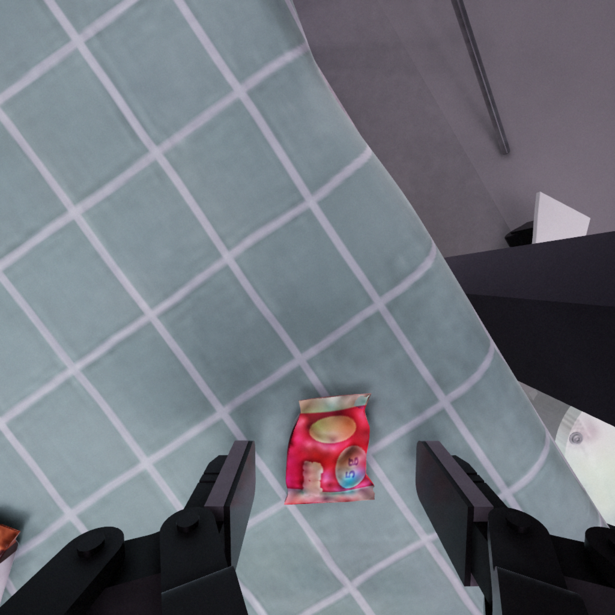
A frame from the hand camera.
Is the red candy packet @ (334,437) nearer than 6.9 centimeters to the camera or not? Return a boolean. false
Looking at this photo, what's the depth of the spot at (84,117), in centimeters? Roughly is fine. 12 centimeters
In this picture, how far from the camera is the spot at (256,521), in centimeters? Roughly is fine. 14 centimeters
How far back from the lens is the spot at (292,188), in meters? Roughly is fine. 0.12 meters
